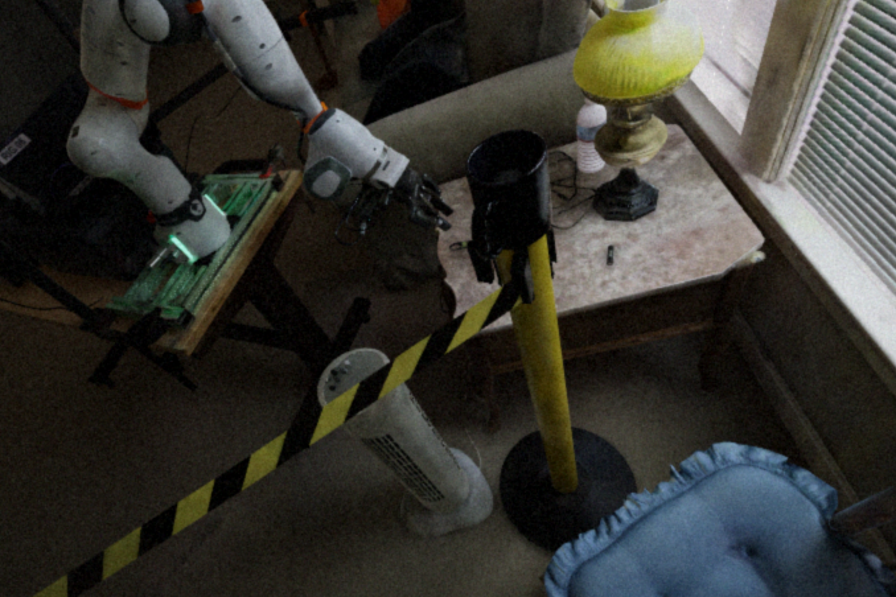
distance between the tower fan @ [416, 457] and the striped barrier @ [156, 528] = 58.0 centimetres
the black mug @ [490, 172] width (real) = 8.0 centimetres
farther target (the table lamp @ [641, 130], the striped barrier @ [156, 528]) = the table lamp
